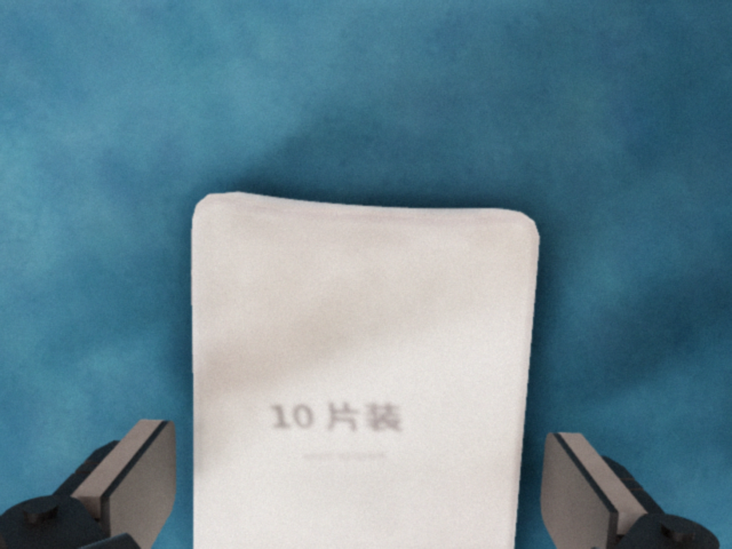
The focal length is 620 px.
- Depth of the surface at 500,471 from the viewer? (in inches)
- 5.8 in.
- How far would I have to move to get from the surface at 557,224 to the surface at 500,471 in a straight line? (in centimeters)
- 6.3 cm.
